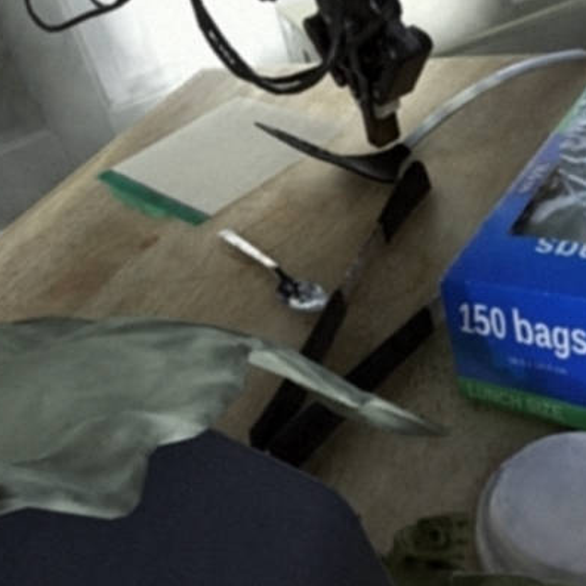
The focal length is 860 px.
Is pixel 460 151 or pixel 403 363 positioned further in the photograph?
pixel 460 151

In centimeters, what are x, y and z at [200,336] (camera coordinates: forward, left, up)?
(16.9, 1.8, -0.8)

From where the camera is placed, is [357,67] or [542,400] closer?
[542,400]

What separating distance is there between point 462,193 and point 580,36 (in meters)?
0.541

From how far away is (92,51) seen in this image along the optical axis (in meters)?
1.419

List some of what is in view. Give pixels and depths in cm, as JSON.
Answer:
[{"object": "clear zip bag", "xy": [178, 184], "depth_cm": 71.4}, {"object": "grey-green cloth", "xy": [55, 421], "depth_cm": 14.5}, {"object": "slotted spatula", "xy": [384, 162], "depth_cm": 64.4}, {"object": "metal spoon", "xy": [289, 292], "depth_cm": 54.5}]

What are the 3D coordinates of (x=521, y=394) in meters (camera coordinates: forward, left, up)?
(0.411, -0.108, -0.048)

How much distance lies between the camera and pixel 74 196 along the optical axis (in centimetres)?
75.2

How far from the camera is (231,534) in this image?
196mm

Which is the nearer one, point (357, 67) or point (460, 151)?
point (357, 67)

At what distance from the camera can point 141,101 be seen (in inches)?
58.09

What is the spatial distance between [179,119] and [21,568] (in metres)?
0.692

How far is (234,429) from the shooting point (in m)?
0.464

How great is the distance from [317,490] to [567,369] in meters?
0.212

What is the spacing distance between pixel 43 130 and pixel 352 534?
1373mm

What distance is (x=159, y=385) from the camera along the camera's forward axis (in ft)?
0.507

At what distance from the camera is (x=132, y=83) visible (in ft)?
4.793

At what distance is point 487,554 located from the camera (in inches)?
13.86
